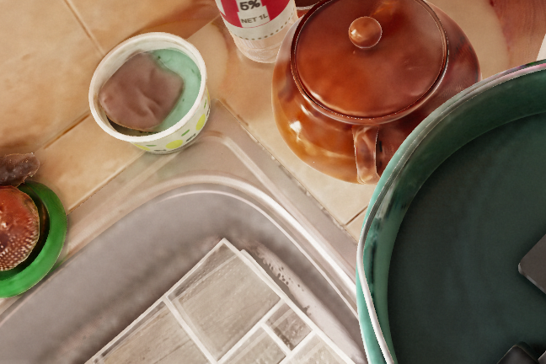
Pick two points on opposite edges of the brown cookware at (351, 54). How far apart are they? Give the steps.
True size: about 13.6 cm
Edges: (294, 54), (444, 54)
Size in the image = 444 - 294 = 150 px
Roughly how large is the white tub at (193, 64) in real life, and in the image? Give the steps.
True size: about 13.1 cm
Edges: (140, 34), (156, 152)
Size in the image = sqrt((156 - 140)^2 + (152 - 34)^2) = 119 px
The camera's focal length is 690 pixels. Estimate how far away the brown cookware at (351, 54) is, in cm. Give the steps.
Depth = focal length * true size / size in the image = 690 * 13.6 / 150 = 62.6 cm
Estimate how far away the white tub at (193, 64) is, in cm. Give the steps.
Depth = focal length * true size / size in the image = 690 * 13.1 / 119 = 76.0 cm
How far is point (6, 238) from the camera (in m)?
0.696
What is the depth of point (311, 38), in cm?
64.9
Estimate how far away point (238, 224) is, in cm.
82.2
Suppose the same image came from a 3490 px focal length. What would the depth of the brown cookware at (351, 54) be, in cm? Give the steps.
Depth = focal length * true size / size in the image = 3490 * 13.6 / 150 = 316.4 cm
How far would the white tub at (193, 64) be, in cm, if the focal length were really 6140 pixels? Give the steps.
Depth = focal length * true size / size in the image = 6140 * 13.1 / 119 = 675.9 cm
